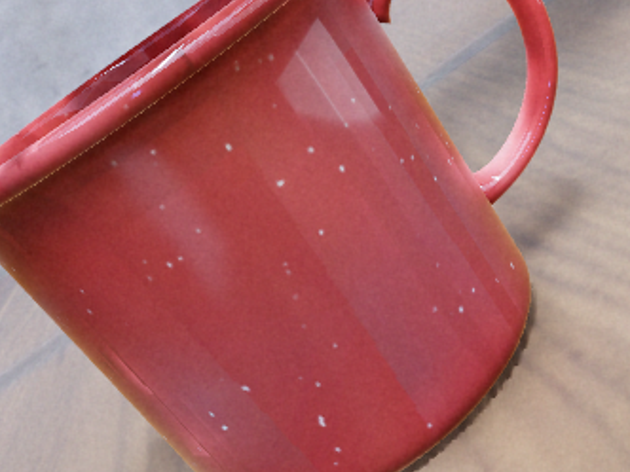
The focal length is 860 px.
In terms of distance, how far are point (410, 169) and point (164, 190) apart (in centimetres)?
4.1

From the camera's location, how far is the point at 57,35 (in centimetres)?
54.6

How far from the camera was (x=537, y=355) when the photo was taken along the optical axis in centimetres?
15.4

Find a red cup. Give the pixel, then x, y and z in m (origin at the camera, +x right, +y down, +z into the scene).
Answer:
[169,237], at (-0.021, 0.000, 0.129)

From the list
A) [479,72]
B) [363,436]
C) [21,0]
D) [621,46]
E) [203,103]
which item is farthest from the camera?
[21,0]

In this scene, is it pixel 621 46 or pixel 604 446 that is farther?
pixel 621 46

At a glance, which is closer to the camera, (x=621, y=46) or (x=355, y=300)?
(x=355, y=300)

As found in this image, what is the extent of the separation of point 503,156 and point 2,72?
17.72 inches

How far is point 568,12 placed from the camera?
0.31 meters

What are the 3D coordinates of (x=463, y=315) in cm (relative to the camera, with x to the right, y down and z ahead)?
(2.5, 1.4, 14.6)

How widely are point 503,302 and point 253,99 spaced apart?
6.0 cm

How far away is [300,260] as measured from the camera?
0.435 feet

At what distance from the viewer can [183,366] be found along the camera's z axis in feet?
0.46

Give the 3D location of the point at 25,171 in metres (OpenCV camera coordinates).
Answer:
(-0.040, -0.009, 0.121)

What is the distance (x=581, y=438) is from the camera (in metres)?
0.13

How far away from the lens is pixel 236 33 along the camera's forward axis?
12.1cm

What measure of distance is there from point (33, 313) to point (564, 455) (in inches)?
13.67

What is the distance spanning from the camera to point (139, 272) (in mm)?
132
